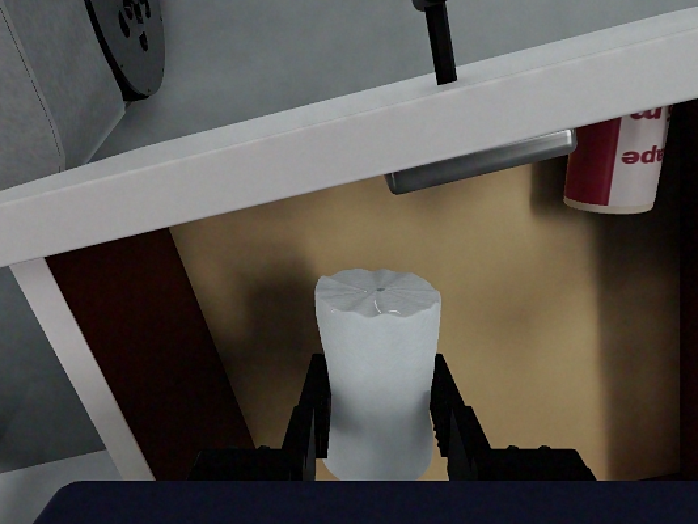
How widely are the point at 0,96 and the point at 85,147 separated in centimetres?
6.8

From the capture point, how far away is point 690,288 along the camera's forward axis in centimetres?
26.6

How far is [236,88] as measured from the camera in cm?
60.7

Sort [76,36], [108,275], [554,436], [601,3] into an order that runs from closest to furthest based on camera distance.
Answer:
[108,275]
[554,436]
[76,36]
[601,3]

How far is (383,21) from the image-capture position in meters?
0.57

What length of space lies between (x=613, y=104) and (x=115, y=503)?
0.13m

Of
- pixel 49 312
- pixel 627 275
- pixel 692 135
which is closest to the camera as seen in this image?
pixel 49 312

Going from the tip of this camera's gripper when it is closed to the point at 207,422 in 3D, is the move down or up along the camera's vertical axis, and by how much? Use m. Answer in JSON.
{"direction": "down", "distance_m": 0.043}

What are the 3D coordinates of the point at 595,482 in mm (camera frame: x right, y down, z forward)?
(52, 47, 101)

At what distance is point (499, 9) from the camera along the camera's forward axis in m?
0.57

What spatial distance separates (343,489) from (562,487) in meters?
0.05

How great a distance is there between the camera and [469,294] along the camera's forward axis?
0.909ft

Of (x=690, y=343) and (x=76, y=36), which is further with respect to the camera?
(x=76, y=36)

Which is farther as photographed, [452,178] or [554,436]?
[554,436]

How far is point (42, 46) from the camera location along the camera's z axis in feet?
0.97

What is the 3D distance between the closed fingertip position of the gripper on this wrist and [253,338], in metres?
0.12

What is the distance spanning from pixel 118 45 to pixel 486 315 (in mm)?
375

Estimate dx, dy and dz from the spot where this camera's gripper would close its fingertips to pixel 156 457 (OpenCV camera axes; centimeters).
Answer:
(-9.1, 4.0, 1.8)

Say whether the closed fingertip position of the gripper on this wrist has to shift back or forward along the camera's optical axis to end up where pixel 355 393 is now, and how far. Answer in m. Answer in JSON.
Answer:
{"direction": "back", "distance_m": 0.028}

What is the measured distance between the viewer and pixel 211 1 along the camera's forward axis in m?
0.55

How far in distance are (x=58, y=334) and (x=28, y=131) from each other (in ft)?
0.65

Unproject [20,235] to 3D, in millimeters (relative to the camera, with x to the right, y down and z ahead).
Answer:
(-68, -6, 100)

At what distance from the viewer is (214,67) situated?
58.9 cm

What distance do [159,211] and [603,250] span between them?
9.82 inches

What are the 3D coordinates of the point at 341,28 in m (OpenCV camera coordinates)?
(-0.009, -0.280, 0.571)

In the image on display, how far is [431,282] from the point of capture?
274 mm

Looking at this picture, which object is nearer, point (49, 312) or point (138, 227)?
point (138, 227)
